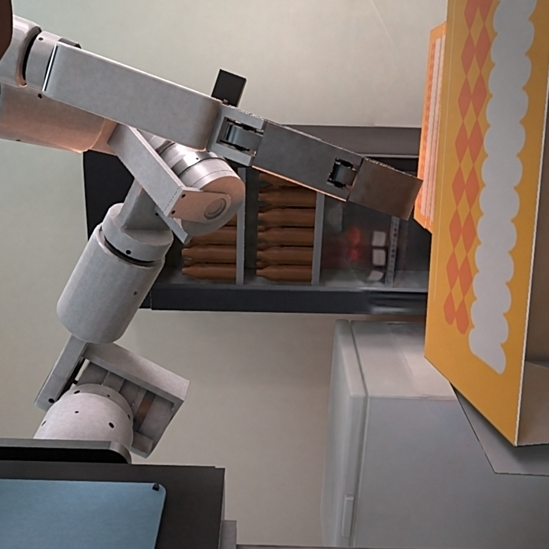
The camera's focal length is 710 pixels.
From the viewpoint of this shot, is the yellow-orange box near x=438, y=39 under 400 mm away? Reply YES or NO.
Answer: NO
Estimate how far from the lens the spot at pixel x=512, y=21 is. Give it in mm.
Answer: 123 mm
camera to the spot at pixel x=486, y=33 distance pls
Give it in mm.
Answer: 135 mm
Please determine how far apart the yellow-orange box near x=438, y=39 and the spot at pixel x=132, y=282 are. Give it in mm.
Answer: 441 mm
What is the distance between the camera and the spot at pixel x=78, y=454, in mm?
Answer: 730 mm
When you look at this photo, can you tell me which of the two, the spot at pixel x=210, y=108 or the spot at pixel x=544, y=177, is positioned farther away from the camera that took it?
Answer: the spot at pixel x=210, y=108
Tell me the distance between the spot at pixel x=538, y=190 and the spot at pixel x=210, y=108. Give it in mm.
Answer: 433 mm
